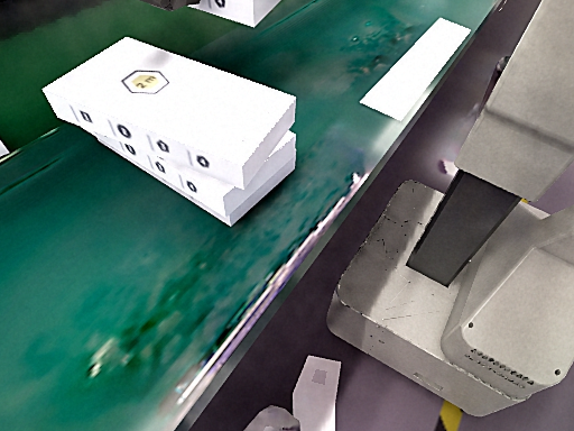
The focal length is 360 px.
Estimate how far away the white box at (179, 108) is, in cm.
33.1
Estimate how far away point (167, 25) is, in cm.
56.4
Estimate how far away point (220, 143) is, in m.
0.307
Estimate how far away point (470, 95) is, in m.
1.940
